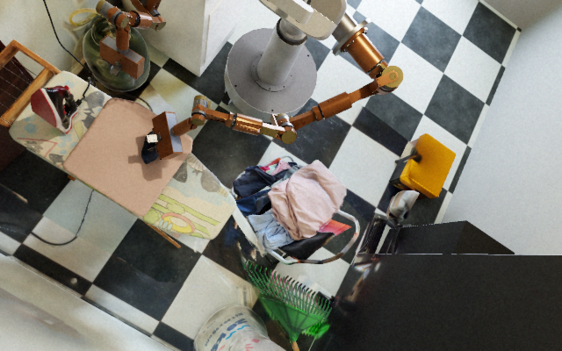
Report the depth value at the crumpled pink cloth @ <307, 185>. Measure in meters. A rough figure will do.
Answer: Approximately 1.9 metres.
Could you estimate how far the navy garment @ <255, 174> is from the camera? Measure in meters. A rough figure will do.
Answer: Approximately 2.0 metres.
the depth at the green rake @ <292, 317>? Measure in meters. A rough figure will do.
Answer: Approximately 1.9 metres.
Which would the camera see as farther away: the point at <435, 154> or the point at <342, 12>?
Answer: The point at <435, 154>.
